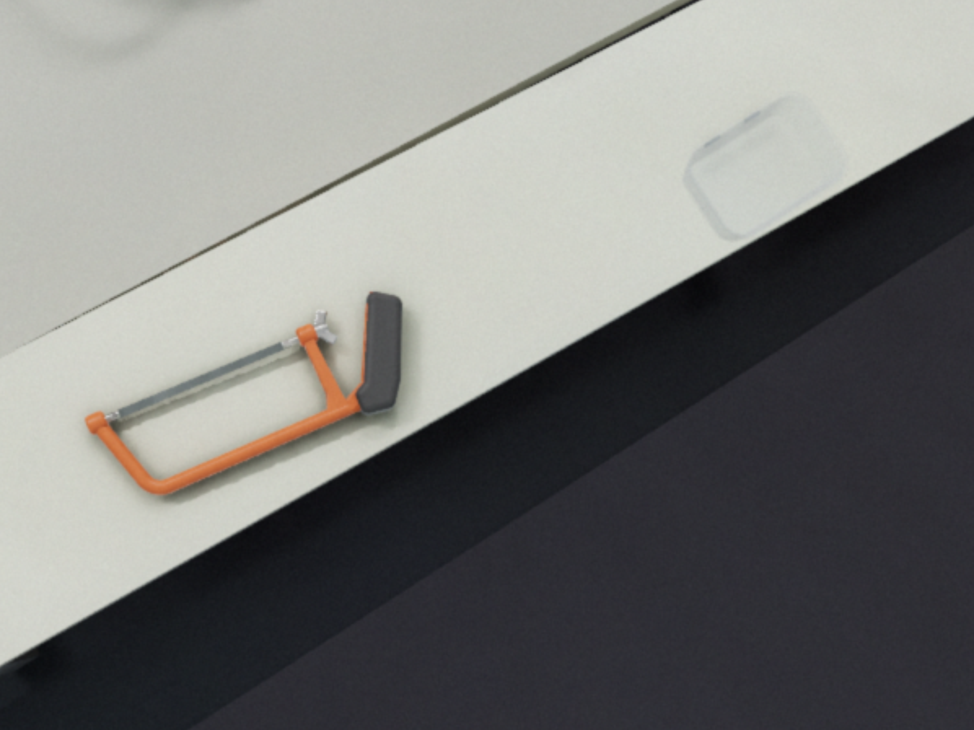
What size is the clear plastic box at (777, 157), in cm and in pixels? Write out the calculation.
True span ≈ 12.8 cm
Edge pixels: (698, 209), (828, 125)
Span in pixels = √((828 − 698)² + (209 − 125)²) = 155 px
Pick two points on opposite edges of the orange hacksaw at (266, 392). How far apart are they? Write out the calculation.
True span ≈ 23.0 cm
Edge pixels: (111, 452), (402, 341)
Span in pixels = √((402 − 111)² + (452 − 341)²) = 311 px
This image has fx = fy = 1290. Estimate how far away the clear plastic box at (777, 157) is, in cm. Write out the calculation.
Depth = focal length × true span ÷ span in pixels = 1290 × 12.8 ÷ 155 = 106.5 cm
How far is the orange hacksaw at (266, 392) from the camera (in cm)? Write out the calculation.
Depth = focal length × true span ÷ span in pixels = 1290 × 23.0 ÷ 311 = 95.4 cm
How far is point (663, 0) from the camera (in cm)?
110.1
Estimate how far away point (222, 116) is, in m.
1.017
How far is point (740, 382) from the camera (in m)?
1.860
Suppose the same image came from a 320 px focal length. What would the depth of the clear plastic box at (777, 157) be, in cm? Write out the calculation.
Depth = focal length × true span ÷ span in pixels = 320 × 12.8 ÷ 155 = 26.4 cm
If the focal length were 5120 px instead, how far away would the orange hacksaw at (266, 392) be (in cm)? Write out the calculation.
Depth = focal length × true span ÷ span in pixels = 5120 × 23.0 ÷ 311 = 378.6 cm
